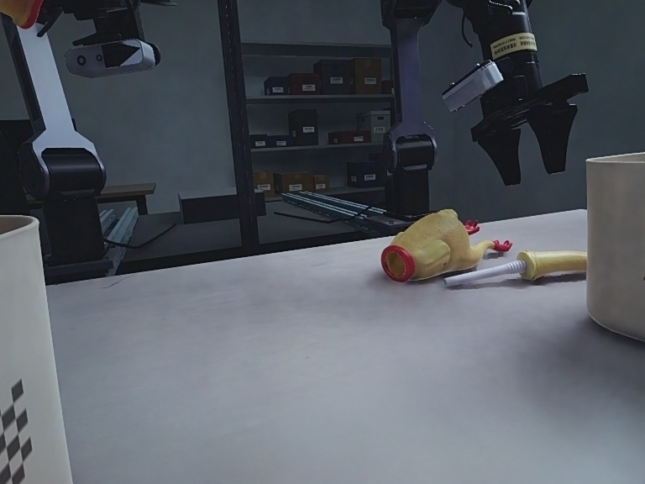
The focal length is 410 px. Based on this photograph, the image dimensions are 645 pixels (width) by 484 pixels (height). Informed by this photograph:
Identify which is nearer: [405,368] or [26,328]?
[26,328]

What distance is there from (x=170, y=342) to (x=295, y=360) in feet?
0.423

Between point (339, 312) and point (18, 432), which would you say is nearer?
point (18, 432)

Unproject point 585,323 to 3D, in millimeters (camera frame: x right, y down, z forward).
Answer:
(241, 75, 375)

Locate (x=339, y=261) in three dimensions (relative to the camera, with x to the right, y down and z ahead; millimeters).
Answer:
(26, 30, 624)

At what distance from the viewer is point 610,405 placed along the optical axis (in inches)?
10.28

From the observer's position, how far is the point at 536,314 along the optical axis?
40.0cm

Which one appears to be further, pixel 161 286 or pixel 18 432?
pixel 161 286

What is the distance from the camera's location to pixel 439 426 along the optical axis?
25.1cm

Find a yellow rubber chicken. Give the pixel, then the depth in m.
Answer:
(432, 245), 0.509 m

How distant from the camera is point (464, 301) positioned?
0.444 metres

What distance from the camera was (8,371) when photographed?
0.467ft

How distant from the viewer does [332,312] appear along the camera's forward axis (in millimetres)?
434

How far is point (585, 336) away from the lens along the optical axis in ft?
1.153

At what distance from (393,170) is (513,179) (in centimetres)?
30.1

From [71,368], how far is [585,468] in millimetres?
374

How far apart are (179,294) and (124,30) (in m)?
0.296

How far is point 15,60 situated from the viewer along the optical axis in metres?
0.581
